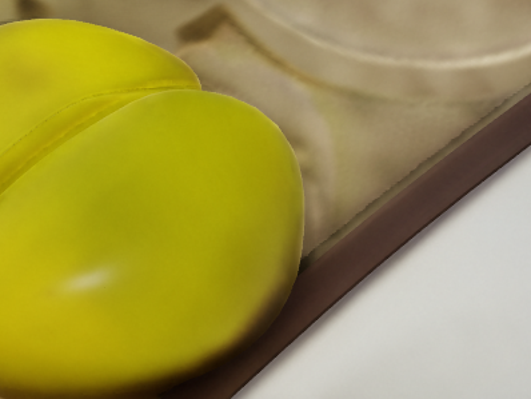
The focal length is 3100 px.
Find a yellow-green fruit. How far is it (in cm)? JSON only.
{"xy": [83, 283], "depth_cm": 44.3}
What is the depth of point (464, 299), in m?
0.467
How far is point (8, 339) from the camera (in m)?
0.445
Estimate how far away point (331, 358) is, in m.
0.459
